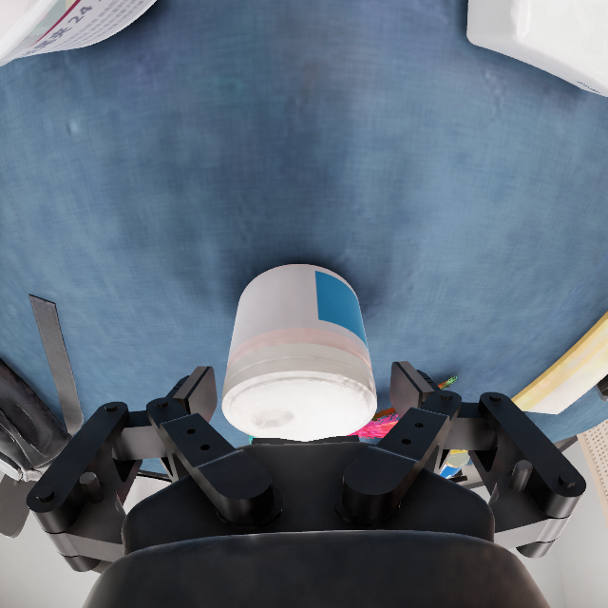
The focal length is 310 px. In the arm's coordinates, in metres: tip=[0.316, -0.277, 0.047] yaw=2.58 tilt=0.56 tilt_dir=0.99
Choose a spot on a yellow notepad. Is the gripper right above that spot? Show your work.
Yellow notepad: at (539, 394)
Where the gripper would land: (302, 314)
Error right in the image ≈ 0.258 m
Error up in the image ≈ -0.127 m
Image right, in the arm's axes = (cos(yaw), sin(yaw)) = (cos(2.58), sin(2.58)) = (-0.846, 0.533)
Image up, in the arm's axes = (-sin(yaw), cos(yaw)) = (-0.533, -0.846)
Move = error right · image right + error up · image up = 0.258 · (-0.846, 0.533) + (-0.127) · (-0.533, -0.846) = (-0.151, 0.245) m
Goal = tip + move = (0.316, -0.277) + (-0.151, 0.245) = (0.165, -0.032) m
Distance to move = √((-0.151)² + 0.245²) = 0.288 m
Lined up (within 0.02 m)? 0.288 ≥ 0.02, so no
